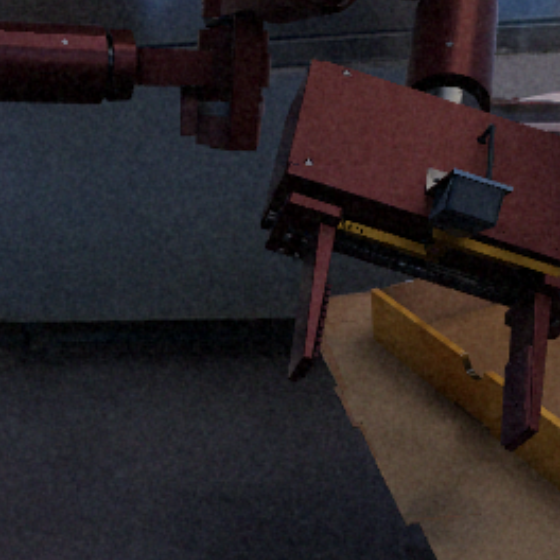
Can you estimate how far the spot at (217, 232) is from the spot at (482, 361) (cm)? Round it. Don't use digits. one hundred fifty-two centimetres
Is the spot at (217, 232) more in the foreground than the spot at (353, 130)? nope
camera to the spot at (391, 66) distance pls
[cm] Round it. Don't use digits. one hundred ninety-nine centimetres
Tell me the distance from the viewpoint to the spot at (141, 261). [cm] Round it. Don't use digits. two hundred nineteen centimetres
The spot at (482, 361) or the spot at (158, 83), farther from camera? the spot at (158, 83)
Checking: how far is the spot at (391, 28) from my camera right now (cm)? Round it. Don't use digits. one hundred ninety-five centimetres
Please determine how far apart the spot at (353, 130) and the spot at (391, 66) are. [cm] Round it. Don't use digits. one hundred fifty-seven centimetres
